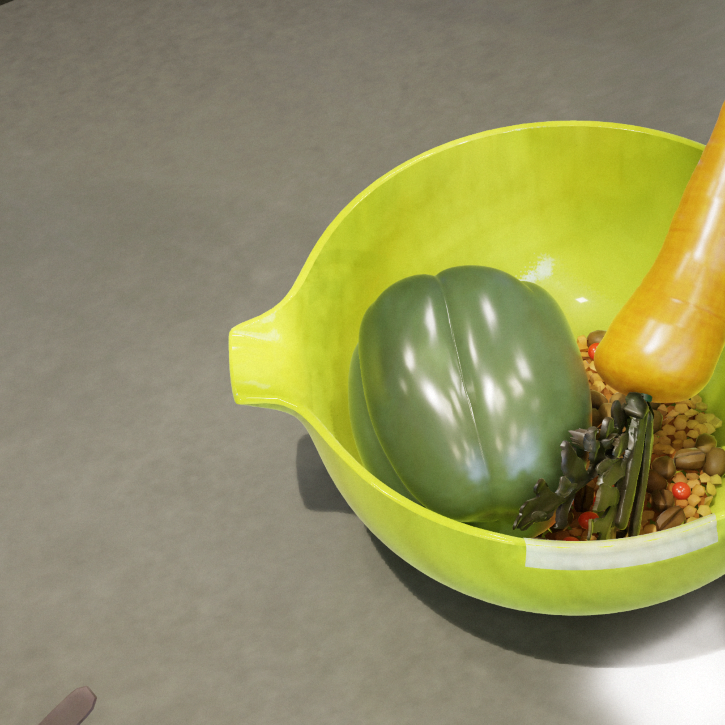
Prompt: How far does the camera sit from the orange vegetable located at (661, 364)? Use a full sentence.
Response: In camera coordinates, the orange vegetable located at (661, 364) has a depth of 59.4 centimetres.

Prompt: How far does pixel (176, 437) lie from the point of view of this shot? Use a full sentence.
Response: The camera depth at pixel (176, 437) is 68.8 centimetres.

Prompt: By how much does the camera's distance to pixel (246, 91) exceed its distance to pixel (606, 411)? Use a full sentence.
Response: Behind pixel (606, 411), at a greater camera distance, sits pixel (246, 91), by 15.9 centimetres.

Prompt: Relative to the camera, is pixel (453, 22) nearer than pixel (174, 464)? Write 1 for yes and 0 for no.
Response: 0

Prompt: Checking: how far is pixel (570, 185) from my camera right now? Use a full sentence.
Response: Pixel (570, 185) has a depth from the camera of 66.9 centimetres.

Prompt: Along the viewing direction, how far away is pixel (122, 410)? Use a full sentence.
Response: Pixel (122, 410) lies at roughly 69.9 centimetres from the camera.

Prompt: Next, the distance between the orange vegetable located at (661, 364) and pixel (246, 91). Use a full sentence.
Response: Between the orange vegetable located at (661, 364) and pixel (246, 91), the distance is 29.2 centimetres.

